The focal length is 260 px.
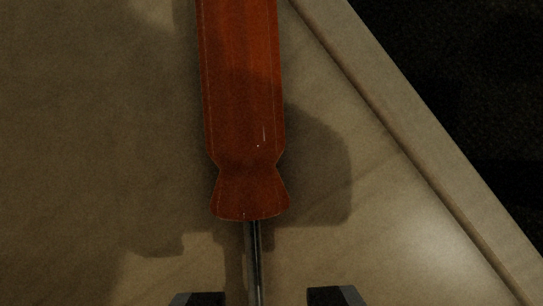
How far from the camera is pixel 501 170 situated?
1.577 ft

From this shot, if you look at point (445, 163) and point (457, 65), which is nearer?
point (445, 163)

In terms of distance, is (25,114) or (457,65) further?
(457,65)

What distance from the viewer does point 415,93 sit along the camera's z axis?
11.1 centimetres

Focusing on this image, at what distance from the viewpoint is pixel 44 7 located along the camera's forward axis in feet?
0.367

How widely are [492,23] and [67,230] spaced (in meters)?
1.151

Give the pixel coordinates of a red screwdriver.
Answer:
(240,150)

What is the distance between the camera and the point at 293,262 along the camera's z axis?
0.115 meters

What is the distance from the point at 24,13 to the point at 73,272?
0.115 m

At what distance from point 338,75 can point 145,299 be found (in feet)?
0.431

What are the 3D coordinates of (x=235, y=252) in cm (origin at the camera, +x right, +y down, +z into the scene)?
(-1.6, 4.4, 11.4)

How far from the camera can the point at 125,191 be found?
0.371 ft

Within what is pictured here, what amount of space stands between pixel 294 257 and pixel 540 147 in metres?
1.110

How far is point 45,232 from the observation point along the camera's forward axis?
113 millimetres

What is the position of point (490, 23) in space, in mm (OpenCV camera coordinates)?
(699, -412, 816)

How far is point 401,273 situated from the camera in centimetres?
11.5

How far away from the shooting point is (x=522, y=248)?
11.2cm
